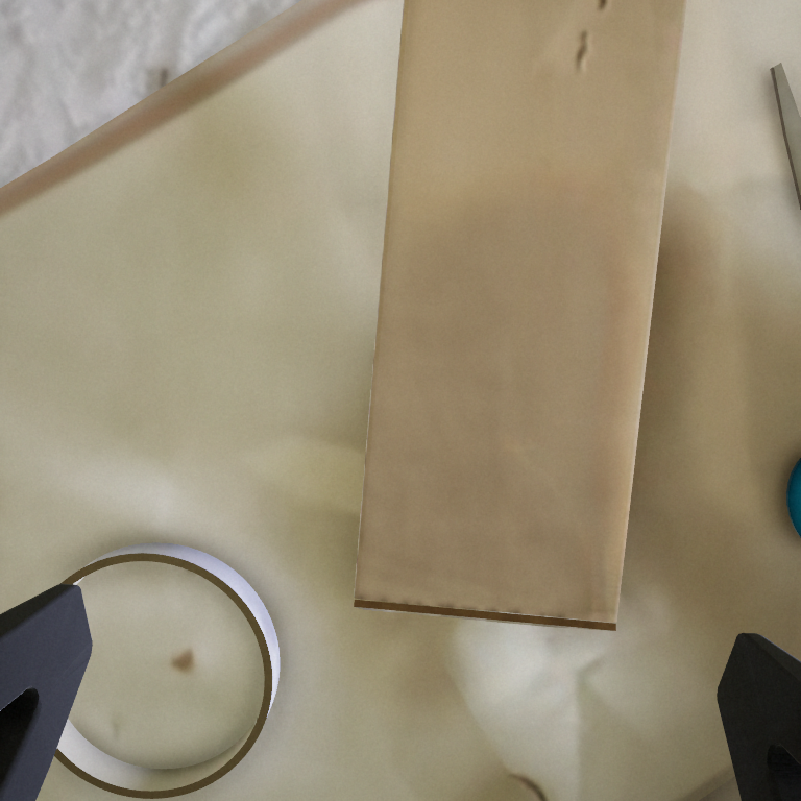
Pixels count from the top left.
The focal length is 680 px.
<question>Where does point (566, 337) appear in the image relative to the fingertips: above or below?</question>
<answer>above</answer>
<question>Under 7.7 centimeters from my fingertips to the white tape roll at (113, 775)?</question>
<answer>no</answer>
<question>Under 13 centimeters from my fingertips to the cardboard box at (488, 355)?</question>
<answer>yes</answer>
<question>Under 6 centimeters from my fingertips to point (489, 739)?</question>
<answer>no</answer>
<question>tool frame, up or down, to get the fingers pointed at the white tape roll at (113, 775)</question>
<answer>down</answer>
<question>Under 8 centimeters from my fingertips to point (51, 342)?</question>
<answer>no</answer>
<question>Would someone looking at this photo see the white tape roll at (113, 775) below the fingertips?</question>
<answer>yes</answer>
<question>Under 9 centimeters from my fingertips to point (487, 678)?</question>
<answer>no</answer>
